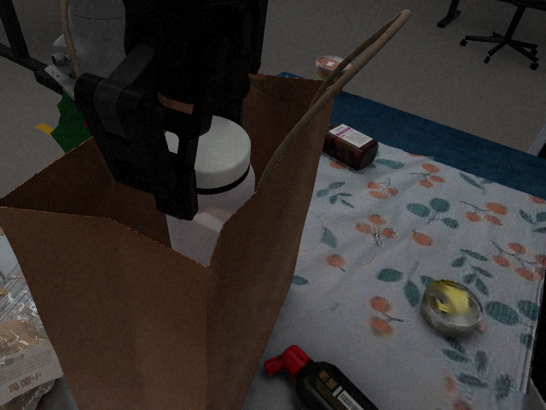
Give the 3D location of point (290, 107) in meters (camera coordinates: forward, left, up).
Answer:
(0.321, -0.014, 0.079)

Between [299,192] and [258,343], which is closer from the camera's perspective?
[299,192]

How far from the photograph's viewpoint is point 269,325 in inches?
15.22

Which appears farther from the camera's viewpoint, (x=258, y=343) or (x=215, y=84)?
(x=258, y=343)

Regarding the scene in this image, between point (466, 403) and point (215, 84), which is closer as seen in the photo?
point (215, 84)

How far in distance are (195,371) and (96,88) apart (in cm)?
14.9

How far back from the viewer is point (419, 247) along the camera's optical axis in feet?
1.77

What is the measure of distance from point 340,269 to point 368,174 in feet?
0.71

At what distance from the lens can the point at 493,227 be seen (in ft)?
1.91

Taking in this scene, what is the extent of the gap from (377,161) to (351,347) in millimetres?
364

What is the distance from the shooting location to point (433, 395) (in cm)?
39.0

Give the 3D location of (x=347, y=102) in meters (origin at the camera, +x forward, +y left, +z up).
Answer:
(0.853, -0.160, 0.220)

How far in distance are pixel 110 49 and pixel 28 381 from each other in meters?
0.56

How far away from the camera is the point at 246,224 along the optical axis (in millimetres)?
201

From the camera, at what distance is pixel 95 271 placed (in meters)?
0.20

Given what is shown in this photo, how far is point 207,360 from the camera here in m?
0.20

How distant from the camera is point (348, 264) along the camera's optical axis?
506mm
